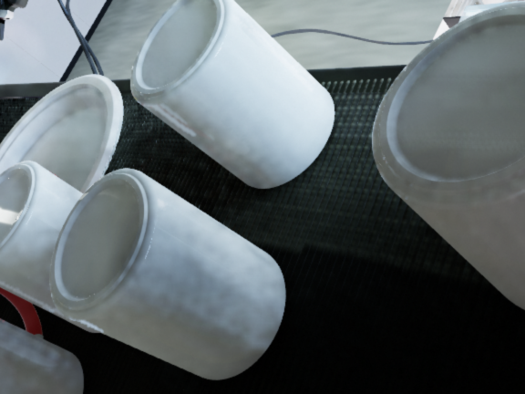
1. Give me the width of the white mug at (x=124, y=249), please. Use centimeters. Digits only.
7.7
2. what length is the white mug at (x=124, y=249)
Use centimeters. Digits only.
12.8
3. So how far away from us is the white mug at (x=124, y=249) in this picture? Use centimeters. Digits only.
31.7
